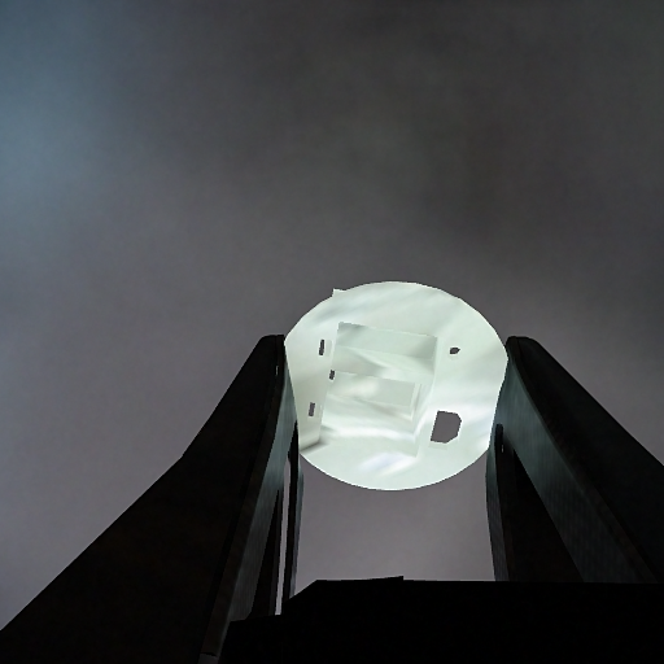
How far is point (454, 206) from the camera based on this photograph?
16.2 cm

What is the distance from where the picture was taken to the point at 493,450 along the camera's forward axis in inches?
4.31

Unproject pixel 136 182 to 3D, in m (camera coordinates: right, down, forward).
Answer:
(-0.040, -0.030, 0.161)

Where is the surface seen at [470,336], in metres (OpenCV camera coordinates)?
(0.018, 0.001, 0.106)

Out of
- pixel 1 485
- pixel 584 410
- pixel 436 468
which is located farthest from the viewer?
pixel 1 485

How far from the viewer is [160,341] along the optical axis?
7.11 inches

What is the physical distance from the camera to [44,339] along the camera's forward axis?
0.181 meters

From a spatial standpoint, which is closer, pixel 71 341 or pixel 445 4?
pixel 445 4

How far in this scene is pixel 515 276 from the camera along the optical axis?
0.556 ft

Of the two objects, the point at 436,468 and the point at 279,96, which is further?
the point at 279,96

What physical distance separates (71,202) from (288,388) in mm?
85

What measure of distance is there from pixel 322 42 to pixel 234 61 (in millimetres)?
17

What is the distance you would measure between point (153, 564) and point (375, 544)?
0.153 metres

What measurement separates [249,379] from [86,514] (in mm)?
130

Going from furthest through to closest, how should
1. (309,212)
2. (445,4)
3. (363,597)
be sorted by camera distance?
(309,212)
(445,4)
(363,597)

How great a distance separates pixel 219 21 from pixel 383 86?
32mm

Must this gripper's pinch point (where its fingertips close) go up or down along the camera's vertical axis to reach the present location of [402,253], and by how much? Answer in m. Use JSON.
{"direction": "up", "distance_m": 0.023}

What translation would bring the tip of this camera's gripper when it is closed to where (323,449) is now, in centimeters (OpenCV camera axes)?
(-1.0, 1.1, 0.1)

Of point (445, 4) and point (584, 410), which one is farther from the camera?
point (445, 4)

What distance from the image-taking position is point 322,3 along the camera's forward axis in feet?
0.470

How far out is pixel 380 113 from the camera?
153 millimetres

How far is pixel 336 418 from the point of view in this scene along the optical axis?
4.76 inches

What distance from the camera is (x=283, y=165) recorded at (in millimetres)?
159

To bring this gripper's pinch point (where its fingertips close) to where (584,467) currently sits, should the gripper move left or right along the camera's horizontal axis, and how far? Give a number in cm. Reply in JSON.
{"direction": "right", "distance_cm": 1.7}

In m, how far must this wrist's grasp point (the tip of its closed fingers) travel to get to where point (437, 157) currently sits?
0.060

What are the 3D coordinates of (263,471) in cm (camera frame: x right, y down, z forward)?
(-0.7, 1.4, 7.8)

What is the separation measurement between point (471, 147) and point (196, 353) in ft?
0.249
